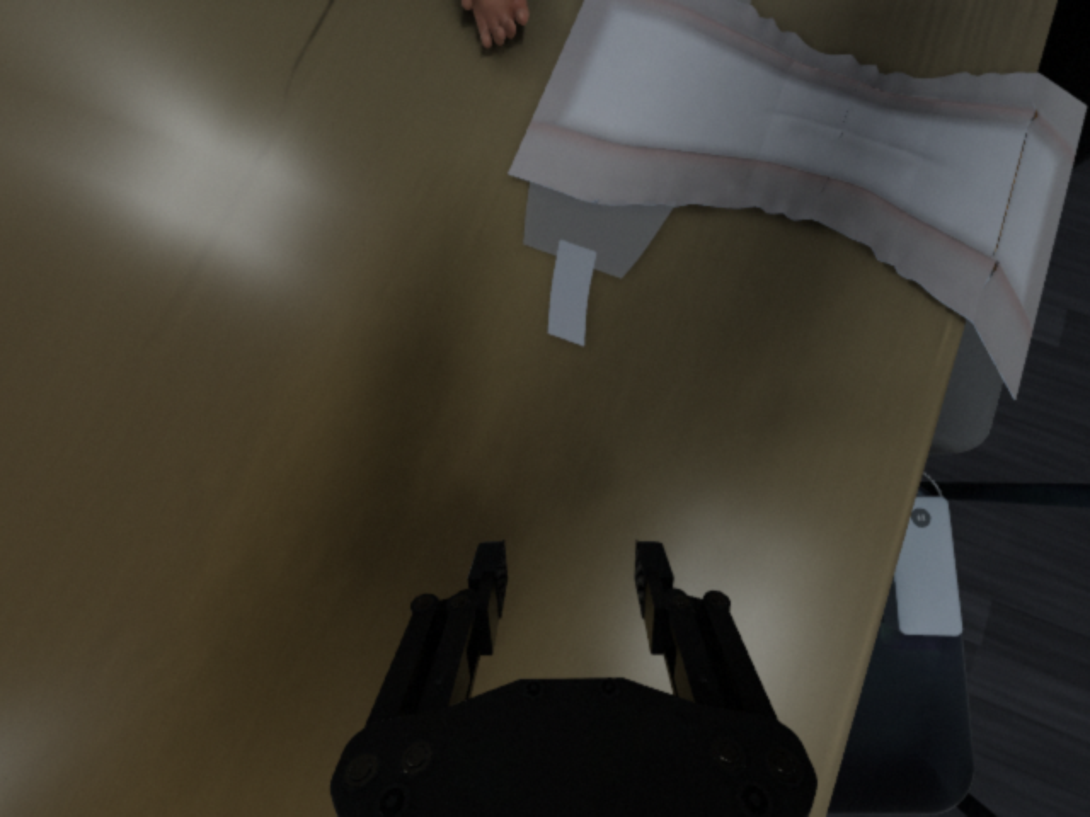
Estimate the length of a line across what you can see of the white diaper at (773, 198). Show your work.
Real size ≈ 31.1 cm
Edges: (522, 138), (1048, 265)
Apparent size = √((1048 − 522)² + (265 − 138)²) = 541 px
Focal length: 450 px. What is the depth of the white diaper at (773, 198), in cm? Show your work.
Distance from the camera = focal length × real size ÷ apparent size = 450 × 31.1 ÷ 541 = 25.9 cm
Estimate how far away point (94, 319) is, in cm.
25.1
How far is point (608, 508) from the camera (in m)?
0.229
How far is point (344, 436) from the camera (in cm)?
23.8
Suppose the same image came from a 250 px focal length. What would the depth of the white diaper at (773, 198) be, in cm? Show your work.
Distance from the camera = focal length × real size ÷ apparent size = 250 × 31.1 ÷ 541 = 14.4 cm
